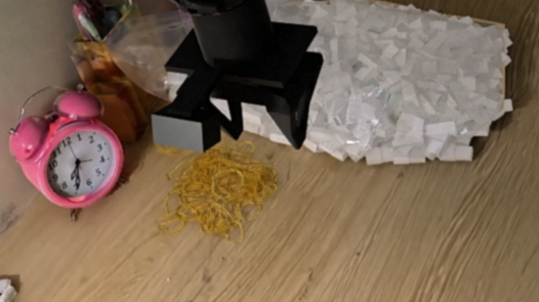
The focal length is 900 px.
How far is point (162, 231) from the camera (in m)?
0.842
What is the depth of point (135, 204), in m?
0.883
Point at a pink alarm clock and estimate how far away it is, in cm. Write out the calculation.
Location: (59, 147)
Endpoints: (26, 176), (102, 123)
Size in the image = sqrt((102 - 26)**2 + (176 - 123)**2) = 93 px
Physical size ~ 9.2 cm
Distance = focal length * physical size / size in the image = 900 * 9.2 / 93 = 89.0 cm
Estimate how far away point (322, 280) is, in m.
0.752
